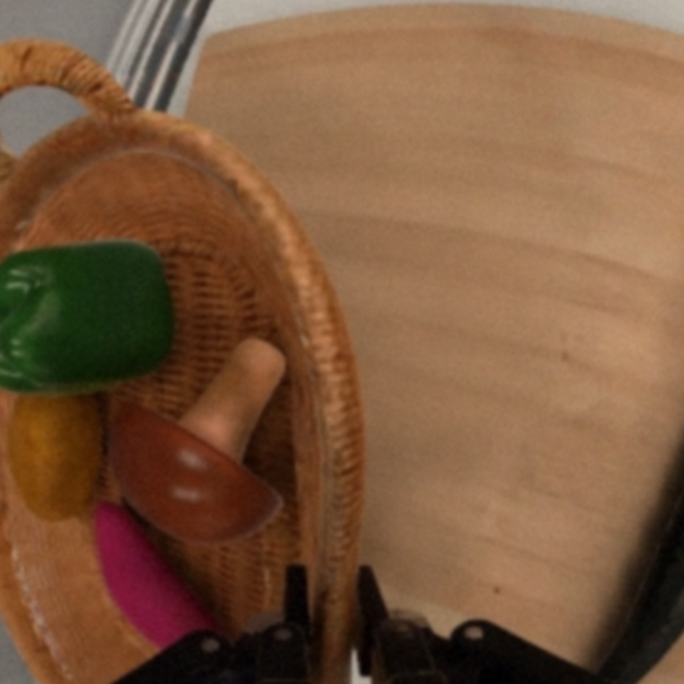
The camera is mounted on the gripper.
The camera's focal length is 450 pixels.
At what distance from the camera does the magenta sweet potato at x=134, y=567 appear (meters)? Approx. 0.189 meters.
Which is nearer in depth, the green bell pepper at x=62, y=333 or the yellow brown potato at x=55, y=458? The green bell pepper.
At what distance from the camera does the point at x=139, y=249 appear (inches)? Approx. 7.2 inches.
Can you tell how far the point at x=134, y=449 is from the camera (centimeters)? Approx. 13.4 centimeters.
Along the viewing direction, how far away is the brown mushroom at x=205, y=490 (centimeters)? Approx. 13.2 centimeters.
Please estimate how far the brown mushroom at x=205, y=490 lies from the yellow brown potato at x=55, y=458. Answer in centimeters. Approx. 12.3 centimeters.
